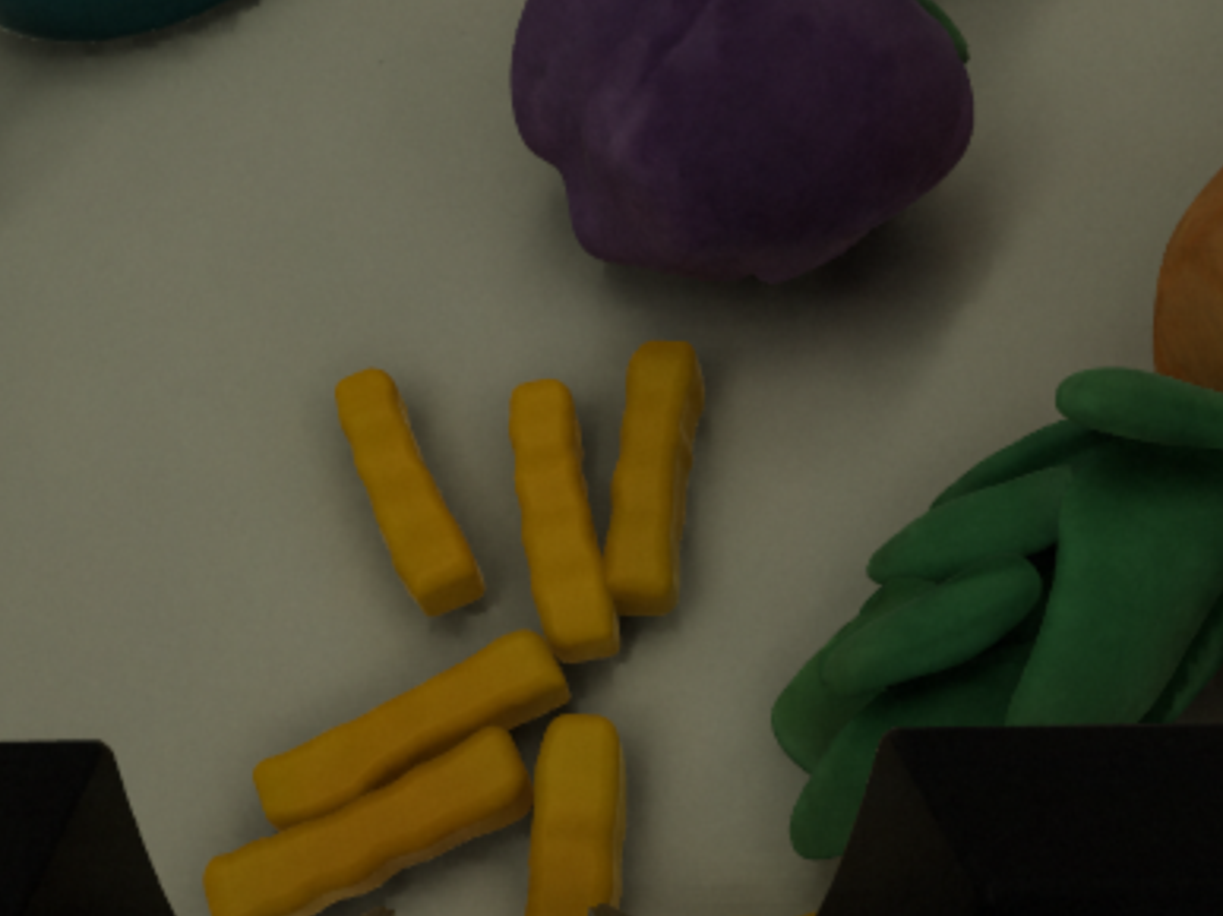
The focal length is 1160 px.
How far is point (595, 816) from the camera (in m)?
0.170
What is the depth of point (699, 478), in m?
0.210
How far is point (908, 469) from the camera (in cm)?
20.3
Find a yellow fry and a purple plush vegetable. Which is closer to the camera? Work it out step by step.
Yellow fry: pixel (595, 835), depth ≈ 16.9 cm
Purple plush vegetable: pixel (643, 42), depth ≈ 19.3 cm
Depths: 16.9 < 19.3
Answer: yellow fry
